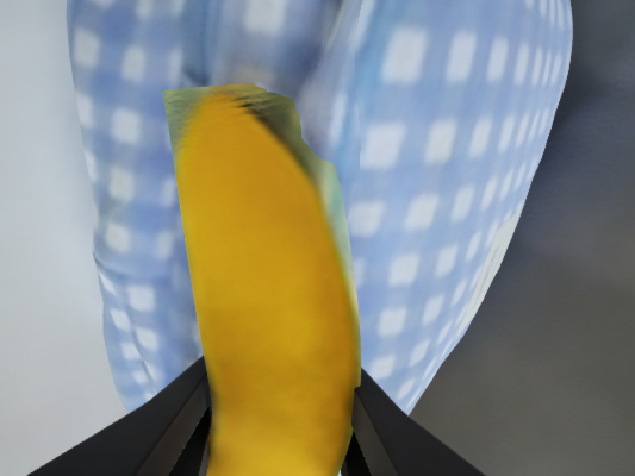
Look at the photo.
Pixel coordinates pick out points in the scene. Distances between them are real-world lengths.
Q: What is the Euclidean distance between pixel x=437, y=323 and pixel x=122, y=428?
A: around 115 millimeters
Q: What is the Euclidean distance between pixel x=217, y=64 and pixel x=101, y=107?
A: around 50 millimeters
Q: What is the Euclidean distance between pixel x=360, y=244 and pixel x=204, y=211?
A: around 43 millimeters
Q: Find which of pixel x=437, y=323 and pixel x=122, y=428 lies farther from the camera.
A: pixel x=437, y=323
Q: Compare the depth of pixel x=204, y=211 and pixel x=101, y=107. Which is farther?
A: pixel x=101, y=107
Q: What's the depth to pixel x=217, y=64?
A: around 106 millimeters
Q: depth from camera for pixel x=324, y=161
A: around 93 millimeters
